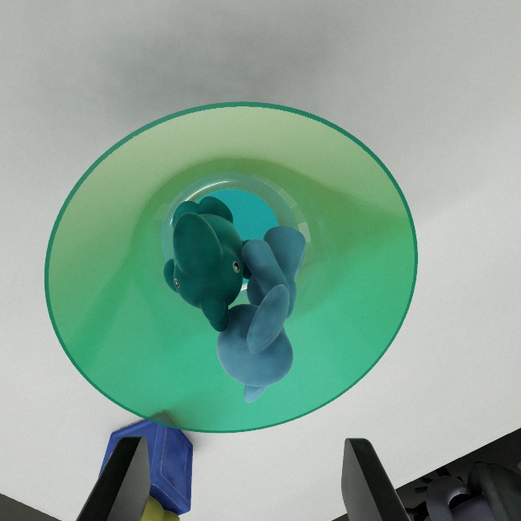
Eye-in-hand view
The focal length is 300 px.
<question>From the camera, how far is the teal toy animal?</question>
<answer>13.0 cm</answer>
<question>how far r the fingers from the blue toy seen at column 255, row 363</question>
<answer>3.8 cm</answer>
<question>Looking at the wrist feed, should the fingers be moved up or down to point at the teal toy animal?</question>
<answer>Up</answer>
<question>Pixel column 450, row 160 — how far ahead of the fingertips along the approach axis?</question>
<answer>12.7 cm</answer>
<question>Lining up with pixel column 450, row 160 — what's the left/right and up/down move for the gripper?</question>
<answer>13.5 cm right, 10.0 cm up</answer>
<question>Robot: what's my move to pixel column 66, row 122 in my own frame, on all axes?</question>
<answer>9.5 cm left, 11.6 cm up, 9.3 cm forward</answer>
